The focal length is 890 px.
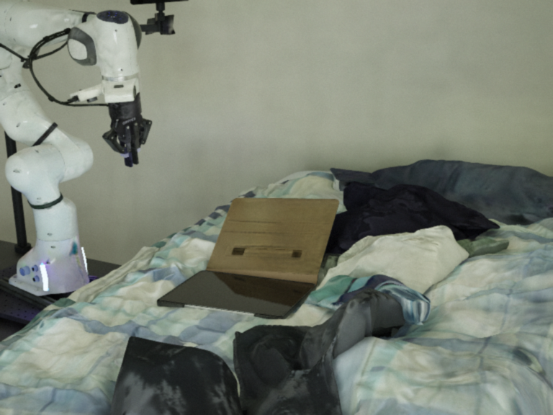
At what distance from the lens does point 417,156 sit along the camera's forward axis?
2885mm

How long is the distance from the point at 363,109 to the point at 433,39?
32.4 cm

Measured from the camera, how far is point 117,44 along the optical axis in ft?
6.337

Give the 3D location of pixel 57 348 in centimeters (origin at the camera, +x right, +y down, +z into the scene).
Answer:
(-41.3, 26.6, 168.5)

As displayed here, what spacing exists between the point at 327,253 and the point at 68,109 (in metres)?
1.674

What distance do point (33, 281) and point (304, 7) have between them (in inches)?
48.78

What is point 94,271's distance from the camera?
2657 mm

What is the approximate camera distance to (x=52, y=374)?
1600mm

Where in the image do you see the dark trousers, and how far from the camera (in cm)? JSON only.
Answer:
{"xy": [303, 373], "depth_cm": 140.7}

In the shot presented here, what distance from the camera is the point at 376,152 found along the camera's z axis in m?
2.936

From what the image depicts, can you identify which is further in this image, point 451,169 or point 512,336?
point 451,169

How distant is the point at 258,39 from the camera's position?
2987 millimetres

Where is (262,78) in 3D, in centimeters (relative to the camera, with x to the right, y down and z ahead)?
(-4.8, -43.8, 302.2)

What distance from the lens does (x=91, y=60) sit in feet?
6.478

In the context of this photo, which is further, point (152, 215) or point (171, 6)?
point (152, 215)

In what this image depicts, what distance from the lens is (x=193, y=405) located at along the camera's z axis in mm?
1308

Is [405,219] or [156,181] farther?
[156,181]

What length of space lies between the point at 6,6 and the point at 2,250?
3.183ft
